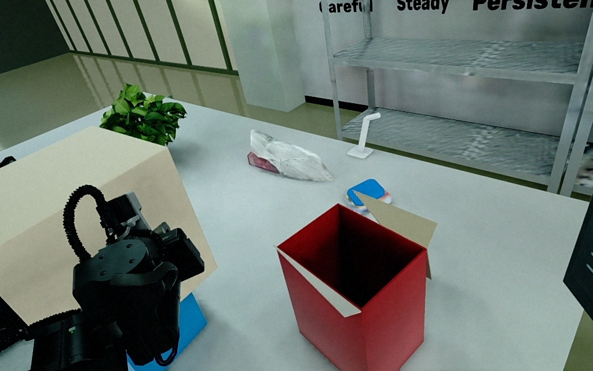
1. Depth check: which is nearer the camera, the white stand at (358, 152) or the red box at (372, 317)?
The red box.
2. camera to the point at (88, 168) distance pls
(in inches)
Approximately 24.0 in.
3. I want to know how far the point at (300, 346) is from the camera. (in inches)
Approximately 30.3 in.
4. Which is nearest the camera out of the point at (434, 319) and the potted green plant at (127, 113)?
The point at (434, 319).
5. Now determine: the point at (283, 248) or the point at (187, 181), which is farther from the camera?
The point at (187, 181).
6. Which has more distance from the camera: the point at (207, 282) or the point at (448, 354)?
The point at (207, 282).
